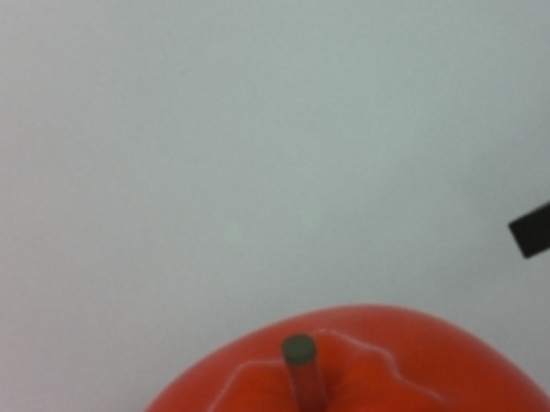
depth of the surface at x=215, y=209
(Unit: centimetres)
65
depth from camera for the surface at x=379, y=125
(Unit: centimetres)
65
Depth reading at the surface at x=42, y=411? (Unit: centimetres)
62
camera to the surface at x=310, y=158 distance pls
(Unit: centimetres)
65
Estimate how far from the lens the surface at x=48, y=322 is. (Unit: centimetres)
64
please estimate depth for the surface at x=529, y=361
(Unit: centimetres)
61
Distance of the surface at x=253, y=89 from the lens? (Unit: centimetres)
66
